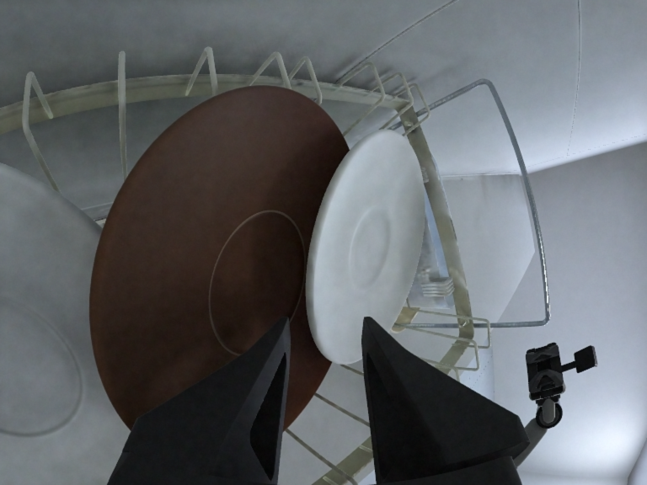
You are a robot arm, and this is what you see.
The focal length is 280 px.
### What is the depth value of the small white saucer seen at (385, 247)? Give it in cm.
Along the camera's viewing axis, the small white saucer seen at (385, 247) is 18.4 cm out.

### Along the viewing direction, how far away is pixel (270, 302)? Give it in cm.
The camera sees pixel (270, 302) at a depth of 12.3 cm.

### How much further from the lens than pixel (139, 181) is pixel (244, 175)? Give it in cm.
Pixel (244, 175) is farther from the camera than pixel (139, 181) by 4.3 cm.

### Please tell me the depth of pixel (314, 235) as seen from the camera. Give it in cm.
Pixel (314, 235) appears at a camera distance of 10.4 cm.

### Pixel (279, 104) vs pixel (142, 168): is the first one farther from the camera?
Yes

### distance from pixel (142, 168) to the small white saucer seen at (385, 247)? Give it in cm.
The real-world distance between pixel (142, 168) and the small white saucer seen at (385, 247) is approximately 15.9 cm.

